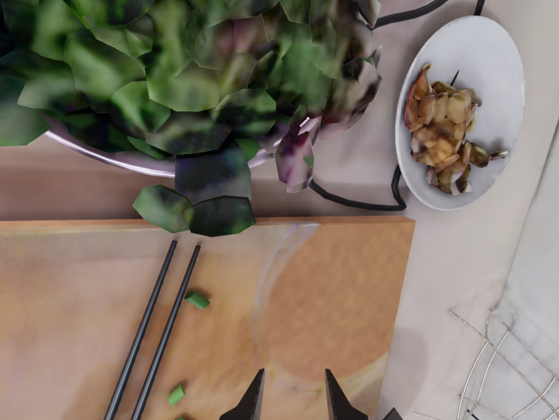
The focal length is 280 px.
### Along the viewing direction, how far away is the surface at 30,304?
0.157 metres

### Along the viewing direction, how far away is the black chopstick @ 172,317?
0.181 metres

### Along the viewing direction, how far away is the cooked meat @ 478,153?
0.265 metres

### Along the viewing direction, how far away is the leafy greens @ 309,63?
0.139 metres

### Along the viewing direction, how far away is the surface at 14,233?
0.145 metres

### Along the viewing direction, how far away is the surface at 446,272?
0.333 metres

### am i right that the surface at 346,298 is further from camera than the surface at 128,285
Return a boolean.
true

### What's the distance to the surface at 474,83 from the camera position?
0.257 metres

